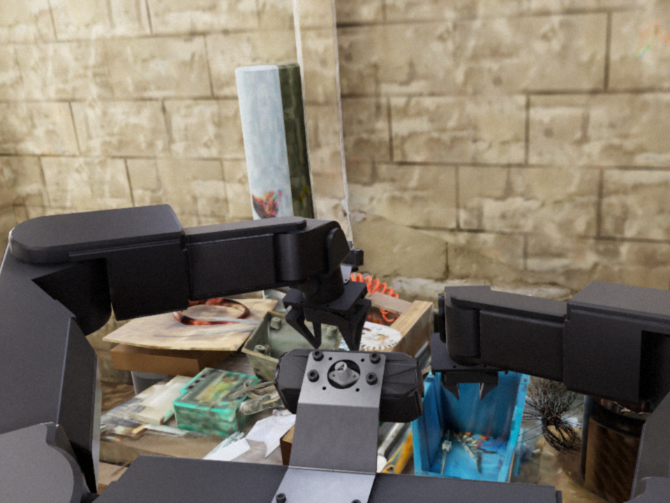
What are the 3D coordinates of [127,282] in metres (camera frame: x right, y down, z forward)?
(-0.216, 0.032, 0.722)

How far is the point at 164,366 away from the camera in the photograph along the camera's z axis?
4.295ft

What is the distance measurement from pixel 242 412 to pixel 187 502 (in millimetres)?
715

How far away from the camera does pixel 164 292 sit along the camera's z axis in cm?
74.4

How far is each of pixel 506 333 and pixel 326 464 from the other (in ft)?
1.281

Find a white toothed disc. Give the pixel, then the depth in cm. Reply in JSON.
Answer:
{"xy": [366, 341], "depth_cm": 114.3}

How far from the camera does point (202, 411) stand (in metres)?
1.104

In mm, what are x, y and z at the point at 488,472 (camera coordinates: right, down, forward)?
(218, 314, 951)

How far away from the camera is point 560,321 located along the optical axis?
0.697 m

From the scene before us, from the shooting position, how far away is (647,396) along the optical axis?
2.179ft

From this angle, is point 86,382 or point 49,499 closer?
point 49,499

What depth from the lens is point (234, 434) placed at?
1089 mm

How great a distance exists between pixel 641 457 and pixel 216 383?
2.737ft

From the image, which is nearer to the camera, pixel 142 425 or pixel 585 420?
pixel 585 420

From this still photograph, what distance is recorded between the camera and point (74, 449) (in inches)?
19.36

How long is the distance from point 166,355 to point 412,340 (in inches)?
18.44

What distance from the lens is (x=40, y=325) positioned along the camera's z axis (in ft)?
1.951

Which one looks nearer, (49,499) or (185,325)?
(49,499)
